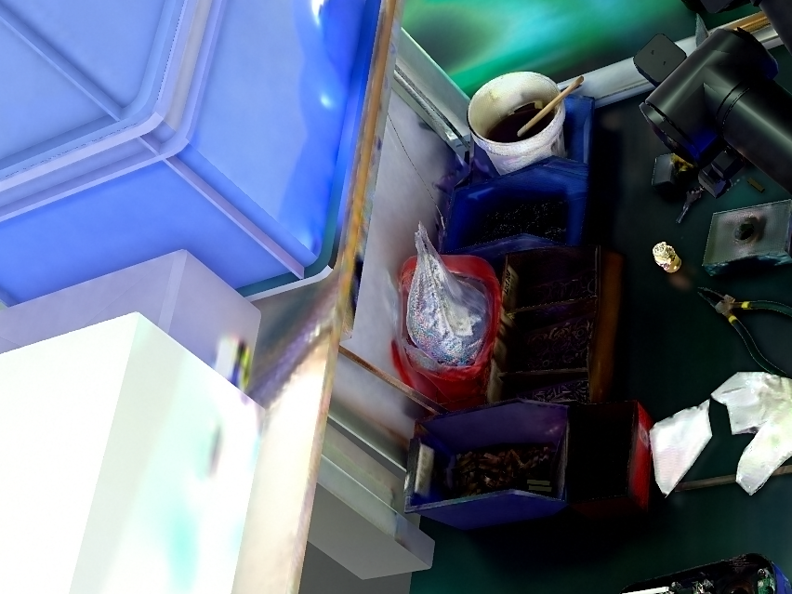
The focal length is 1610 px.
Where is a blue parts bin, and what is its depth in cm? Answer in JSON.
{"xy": [480, 434], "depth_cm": 196.6}
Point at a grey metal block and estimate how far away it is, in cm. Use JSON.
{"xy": [763, 237], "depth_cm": 190.8}
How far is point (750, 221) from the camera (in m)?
1.93
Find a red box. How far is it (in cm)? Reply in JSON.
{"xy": [638, 497], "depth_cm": 181.2}
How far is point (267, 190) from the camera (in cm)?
154.4
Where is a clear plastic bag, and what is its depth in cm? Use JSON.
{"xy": [439, 326], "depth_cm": 199.1}
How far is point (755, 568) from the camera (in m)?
1.66
